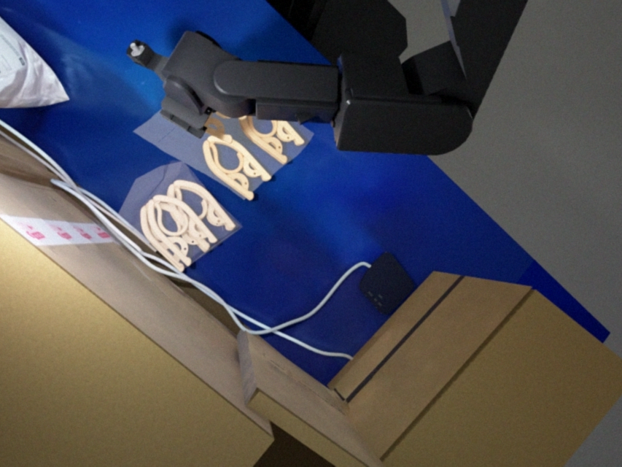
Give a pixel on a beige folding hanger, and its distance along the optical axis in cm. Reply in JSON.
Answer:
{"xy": [241, 150], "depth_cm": 82.8}

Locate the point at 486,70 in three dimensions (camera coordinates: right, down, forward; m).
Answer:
(0.202, -0.187, 0.531)

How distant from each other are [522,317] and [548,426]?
15.2 centimetres

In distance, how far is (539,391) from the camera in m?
0.619

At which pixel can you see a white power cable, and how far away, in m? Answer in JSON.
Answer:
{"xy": [195, 282], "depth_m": 0.815}

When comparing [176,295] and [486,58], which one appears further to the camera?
[176,295]

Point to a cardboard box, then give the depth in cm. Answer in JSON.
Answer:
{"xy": [450, 376], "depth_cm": 60.1}

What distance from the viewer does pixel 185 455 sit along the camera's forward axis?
0.478m

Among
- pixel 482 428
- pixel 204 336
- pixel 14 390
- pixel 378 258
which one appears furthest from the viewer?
pixel 378 258

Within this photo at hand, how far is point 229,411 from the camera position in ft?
1.596

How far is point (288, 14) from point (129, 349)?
1187 millimetres

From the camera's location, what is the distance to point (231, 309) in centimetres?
83.7

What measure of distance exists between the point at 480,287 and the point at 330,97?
0.383m

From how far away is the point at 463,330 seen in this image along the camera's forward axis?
26.14 inches

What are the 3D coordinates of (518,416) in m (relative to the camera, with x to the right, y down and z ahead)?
(0.275, 0.242, 0.613)

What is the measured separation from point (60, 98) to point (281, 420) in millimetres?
648

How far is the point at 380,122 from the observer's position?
1.836 ft

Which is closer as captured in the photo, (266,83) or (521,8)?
(521,8)

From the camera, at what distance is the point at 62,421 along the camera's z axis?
0.457 m

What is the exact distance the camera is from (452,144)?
1.947 feet
